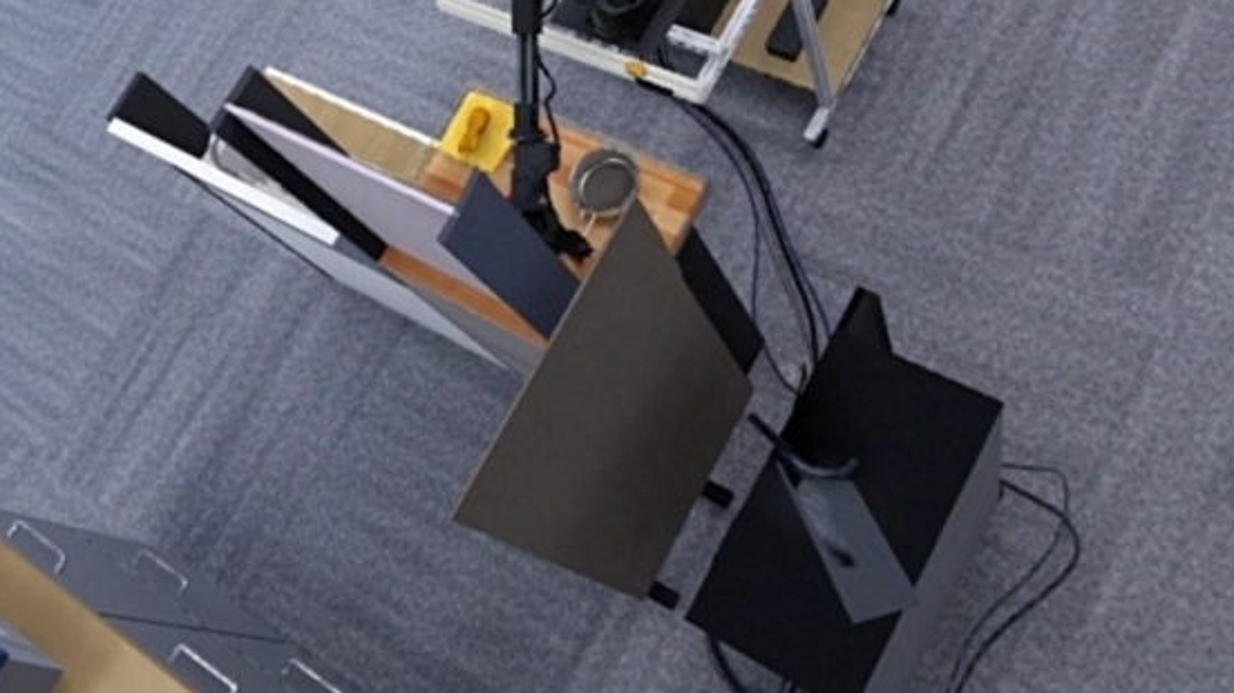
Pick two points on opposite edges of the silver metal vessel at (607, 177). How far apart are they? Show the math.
Physical span ≈ 9.8 cm
Opposite edges: (579, 206), (630, 155)
Span in the image = sqrt((630 - 579)^2 + (206 - 155)^2) = 72 px
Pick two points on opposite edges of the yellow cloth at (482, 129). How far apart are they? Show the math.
Physical span ≈ 10.6 cm
Opposite edges: (465, 165), (497, 100)
Span in the image = sqrt((497 - 465)^2 + (165 - 100)^2) = 72 px
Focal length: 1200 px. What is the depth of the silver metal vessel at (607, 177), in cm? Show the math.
Depth = focal length * physical span / span in the image = 1200 * 9.8 / 72 = 163.3 cm
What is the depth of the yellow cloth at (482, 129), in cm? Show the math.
Depth = focal length * physical span / span in the image = 1200 * 10.6 / 72 = 176.7 cm
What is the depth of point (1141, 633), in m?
1.791
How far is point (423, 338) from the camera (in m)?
2.335
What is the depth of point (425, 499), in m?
2.211
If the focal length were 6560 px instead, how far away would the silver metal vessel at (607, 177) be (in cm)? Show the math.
Depth = focal length * physical span / span in the image = 6560 * 9.8 / 72 = 892.9 cm
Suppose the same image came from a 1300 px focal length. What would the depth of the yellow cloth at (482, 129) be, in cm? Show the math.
Depth = focal length * physical span / span in the image = 1300 * 10.6 / 72 = 191.4 cm
